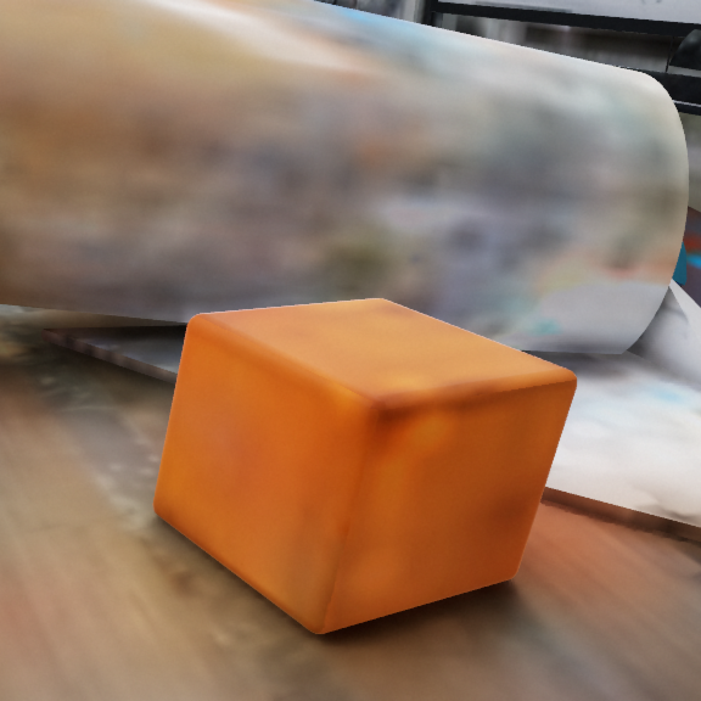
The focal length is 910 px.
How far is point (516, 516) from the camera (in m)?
0.200
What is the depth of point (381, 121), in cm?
28.2
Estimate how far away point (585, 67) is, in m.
0.331
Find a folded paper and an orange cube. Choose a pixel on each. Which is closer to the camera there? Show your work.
Folded paper: pixel (689, 347), depth ≈ 32.6 cm
Orange cube: pixel (370, 461), depth ≈ 17.3 cm
Compare the depths: 17.3 < 32.6
Closer to the camera: orange cube
